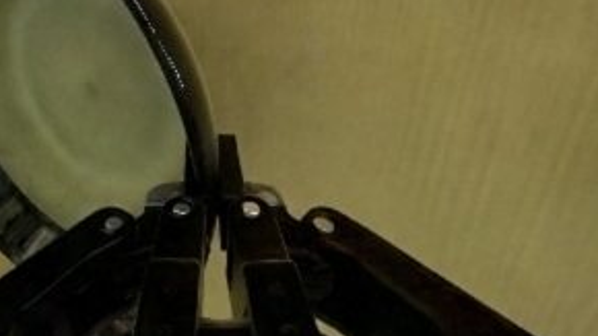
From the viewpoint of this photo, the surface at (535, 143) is 21 centimetres away.
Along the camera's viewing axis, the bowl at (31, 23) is 18 centimetres out.
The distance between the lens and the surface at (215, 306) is 32 centimetres.
